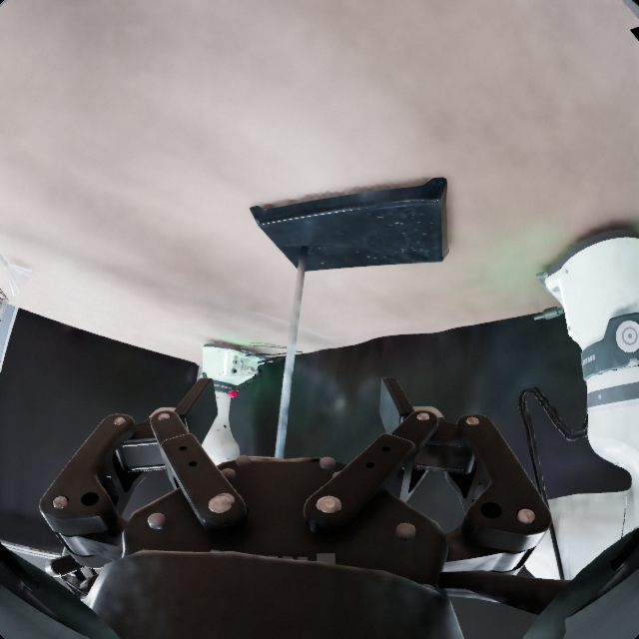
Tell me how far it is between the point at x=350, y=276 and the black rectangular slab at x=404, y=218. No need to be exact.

0.18 meters.

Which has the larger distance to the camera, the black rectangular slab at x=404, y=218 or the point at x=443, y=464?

The black rectangular slab at x=404, y=218.

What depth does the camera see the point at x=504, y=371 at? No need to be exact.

0.51 meters.

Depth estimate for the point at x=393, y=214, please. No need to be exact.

0.28 meters.

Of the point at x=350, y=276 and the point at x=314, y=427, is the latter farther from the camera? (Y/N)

Y.

